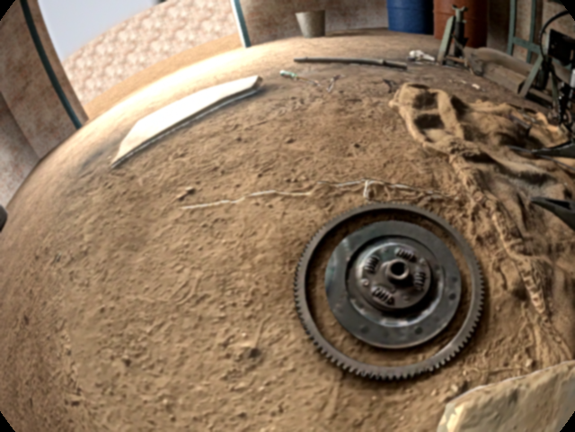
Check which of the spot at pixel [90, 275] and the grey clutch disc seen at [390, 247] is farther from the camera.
The spot at pixel [90, 275].
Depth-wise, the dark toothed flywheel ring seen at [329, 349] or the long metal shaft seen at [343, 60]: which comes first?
The dark toothed flywheel ring.
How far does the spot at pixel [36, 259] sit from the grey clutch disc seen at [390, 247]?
Approximately 37.9 inches.
